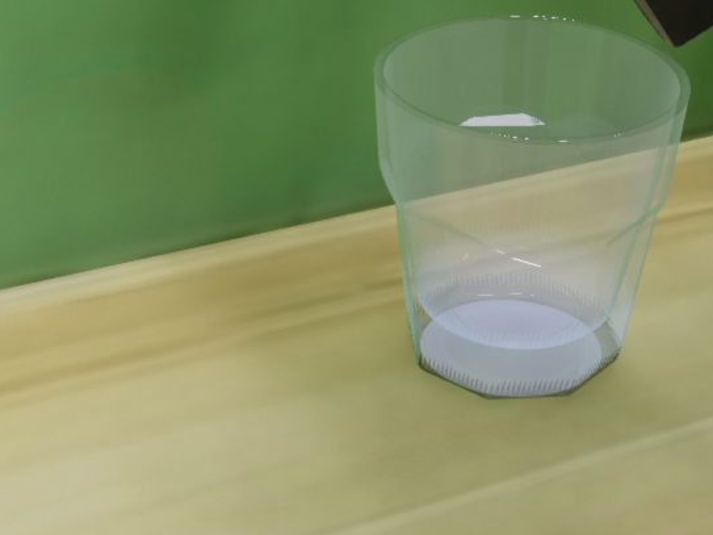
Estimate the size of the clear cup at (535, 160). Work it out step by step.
True size: about 11.3 cm
Opposite edges: (529, 13), (545, 398)
Size in pixels = sqrt((545 - 529)^2 + (398 - 13)^2) = 385 px
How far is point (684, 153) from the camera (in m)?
0.644
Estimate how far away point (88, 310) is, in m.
0.531
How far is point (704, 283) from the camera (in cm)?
56.4
